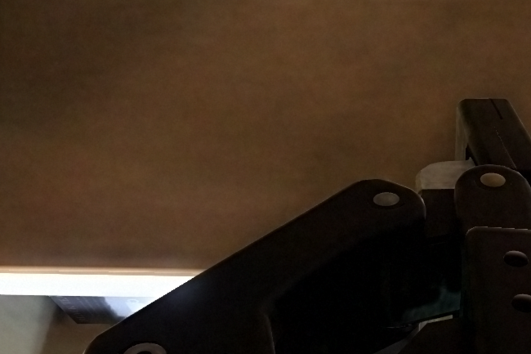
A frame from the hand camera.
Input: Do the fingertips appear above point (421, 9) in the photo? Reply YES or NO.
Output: NO
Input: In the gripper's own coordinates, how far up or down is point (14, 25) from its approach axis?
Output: 1.3 centimeters up
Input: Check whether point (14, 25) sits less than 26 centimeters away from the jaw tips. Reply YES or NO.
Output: YES
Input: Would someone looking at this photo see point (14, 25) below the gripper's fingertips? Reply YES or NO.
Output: NO
